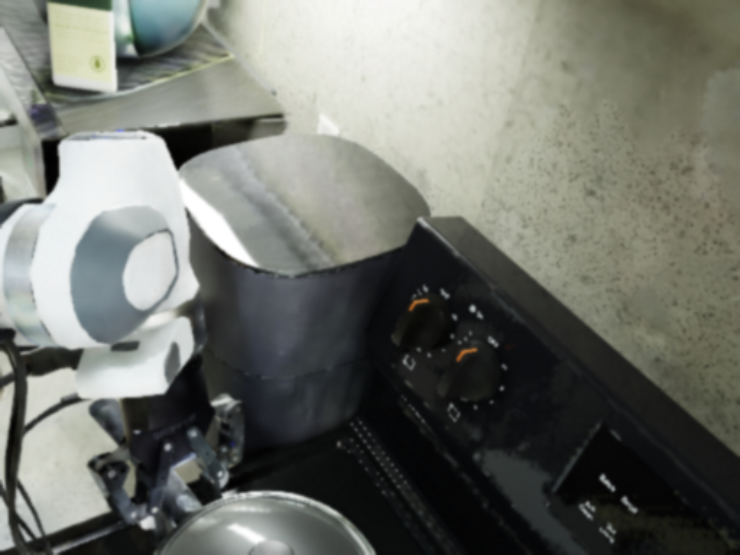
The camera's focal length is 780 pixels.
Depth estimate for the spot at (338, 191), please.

86.4cm.

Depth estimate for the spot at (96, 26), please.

94.6cm.

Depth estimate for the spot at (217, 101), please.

103.4cm.

